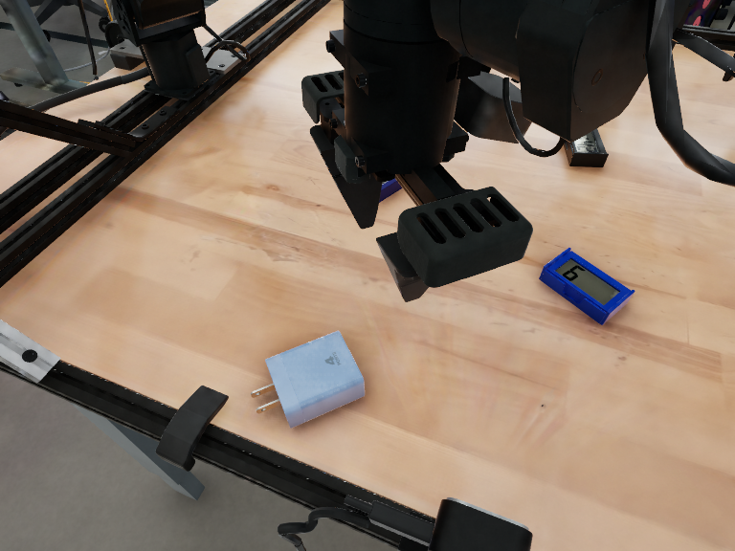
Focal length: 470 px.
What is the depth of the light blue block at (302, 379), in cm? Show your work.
True size ≈ 4.9 cm
Endpoints: (290, 349), (318, 416)
Size in the image = √((318 − 290)² + (416 − 349)²) = 73 px
Depth = focal length × true size / size in the image = 470 × 4.9 / 73 = 31.5 cm
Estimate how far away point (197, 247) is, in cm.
43.0
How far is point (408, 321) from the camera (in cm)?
37.1
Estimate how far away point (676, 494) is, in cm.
28.5
